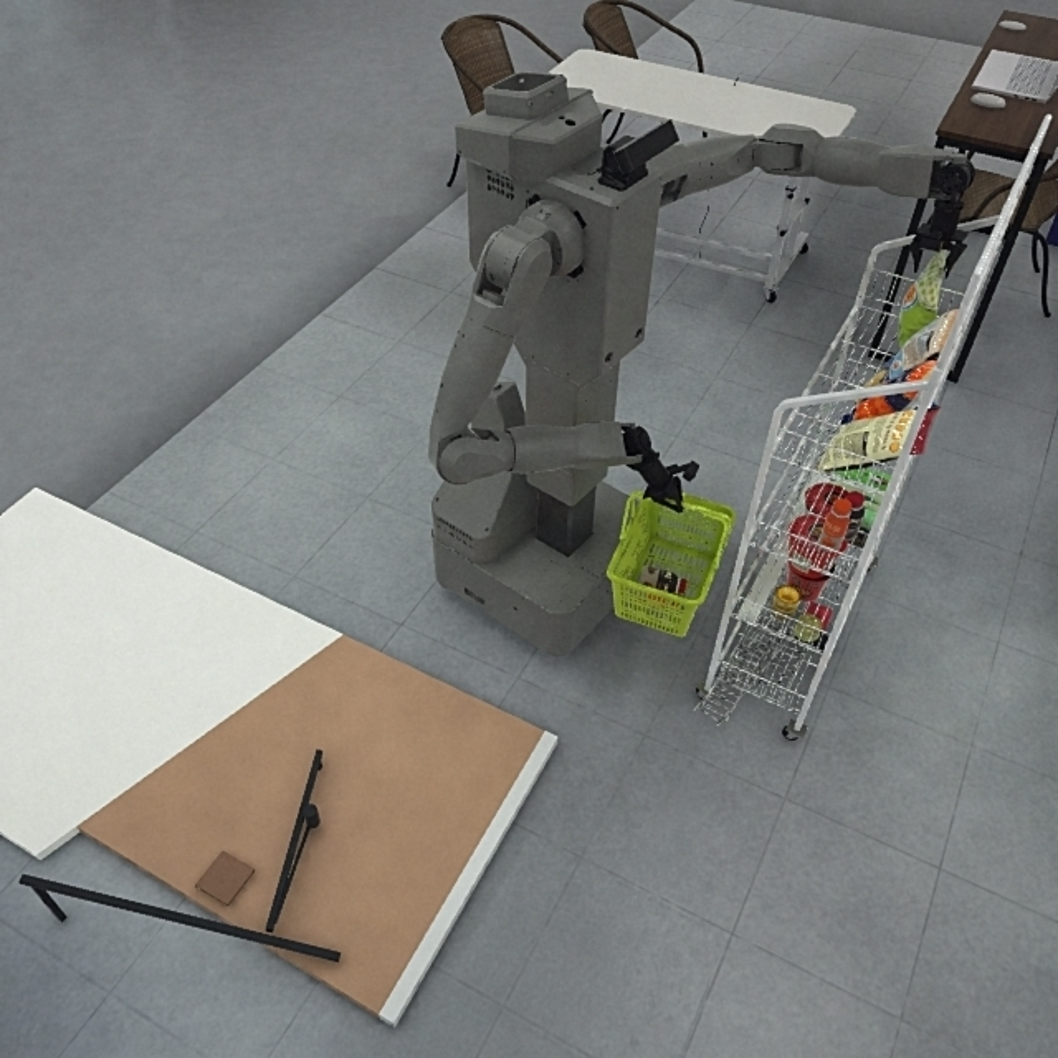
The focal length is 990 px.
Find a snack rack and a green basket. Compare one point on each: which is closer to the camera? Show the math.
Snack rack: pixel (987, 255), depth ≈ 164.3 cm
Green basket: pixel (630, 543), depth ≈ 253.5 cm
Depths: 164.3 < 253.5
Answer: snack rack
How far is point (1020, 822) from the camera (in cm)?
249.0
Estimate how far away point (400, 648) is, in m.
2.842
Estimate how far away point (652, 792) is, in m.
2.537
